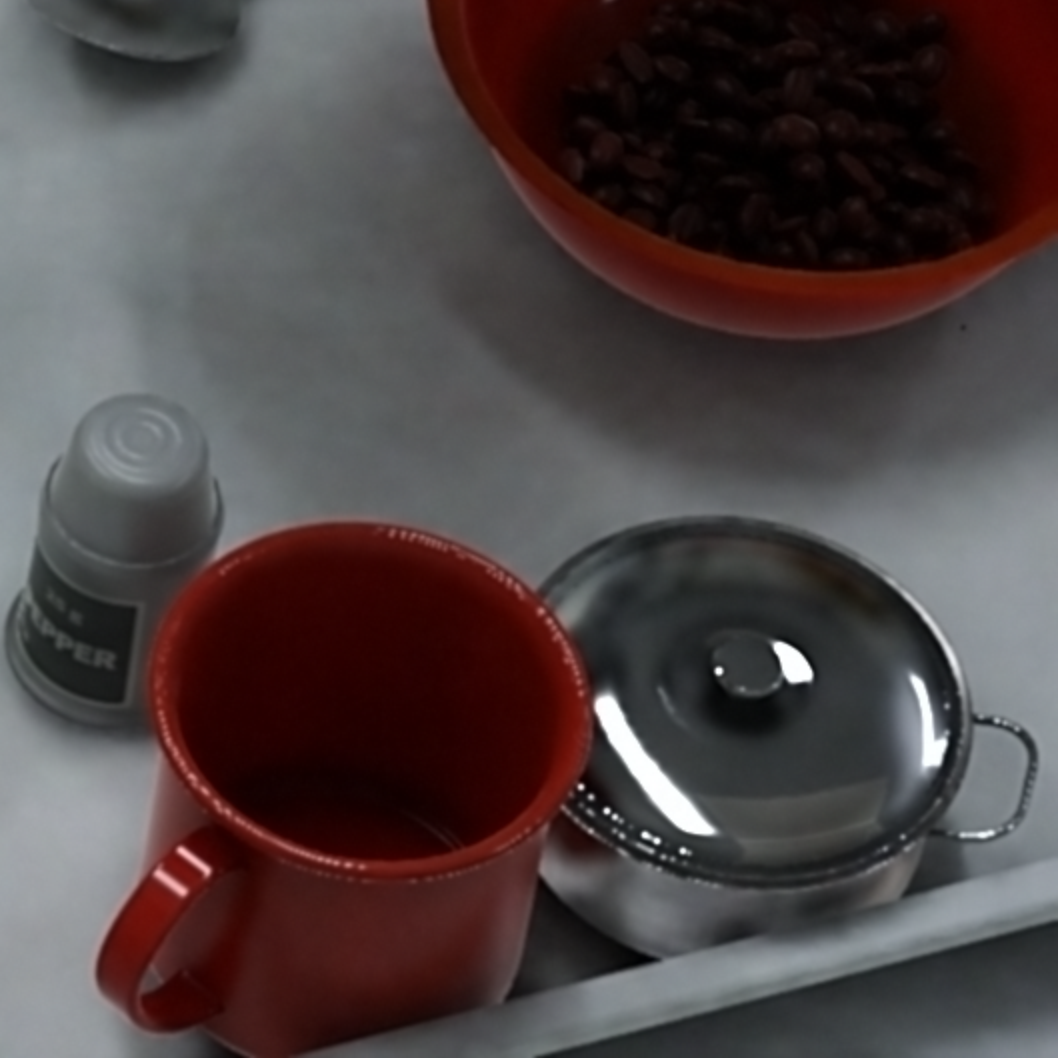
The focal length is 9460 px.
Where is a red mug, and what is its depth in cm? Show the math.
Pixel: (285, 925)
Endpoints: (158, 762), (545, 830)
Span in the image = √((545 − 158)² + (830 − 762)²) = 393 px
True span ≈ 7.9 cm
Distance = focal length × true span ÷ span in the image = 9460 × 7.9 ÷ 393 = 190.2 cm
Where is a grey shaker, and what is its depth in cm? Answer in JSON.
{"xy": [127, 517], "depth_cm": 197.3}
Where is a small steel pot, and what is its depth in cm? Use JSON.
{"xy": [605, 897], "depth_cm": 197.3}
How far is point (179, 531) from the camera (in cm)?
197.8
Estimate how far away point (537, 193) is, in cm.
207.0
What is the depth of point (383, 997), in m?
1.931
